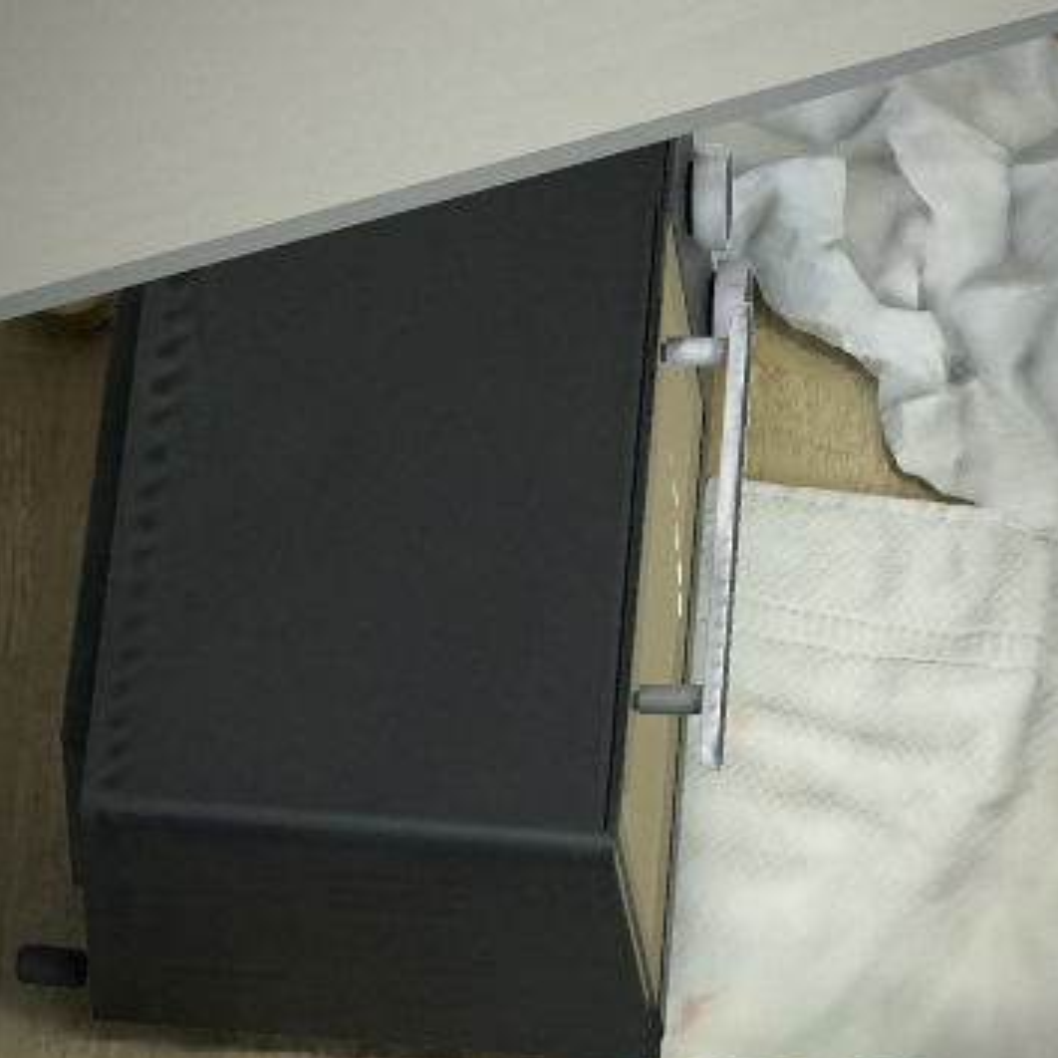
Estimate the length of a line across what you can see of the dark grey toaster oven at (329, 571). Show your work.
Physical span ≈ 25.6 cm
Opposite edges: (84, 552), (735, 604)
Span in the image = √((735 - 84)² + (604 - 552)²) = 653 px
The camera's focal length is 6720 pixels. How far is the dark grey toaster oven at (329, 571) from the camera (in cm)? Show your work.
Distance = focal length · physical span / span in the image = 6720 · 25.6 / 653 = 263.4 cm
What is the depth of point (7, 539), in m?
2.81
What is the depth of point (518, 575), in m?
2.57
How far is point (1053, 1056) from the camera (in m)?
2.71
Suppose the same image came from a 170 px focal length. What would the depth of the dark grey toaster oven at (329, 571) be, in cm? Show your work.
Distance = focal length · physical span / span in the image = 170 · 25.6 / 653 = 6.7 cm
